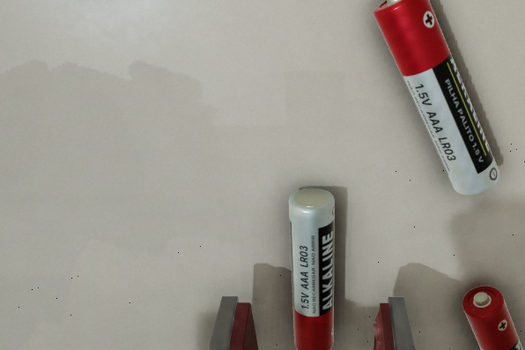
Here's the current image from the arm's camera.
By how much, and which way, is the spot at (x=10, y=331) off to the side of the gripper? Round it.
Approximately 8 cm to the left.
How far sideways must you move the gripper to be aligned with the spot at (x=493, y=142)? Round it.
Close to 4 cm to the right.
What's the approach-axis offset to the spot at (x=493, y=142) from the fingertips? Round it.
Around 2 cm forward.
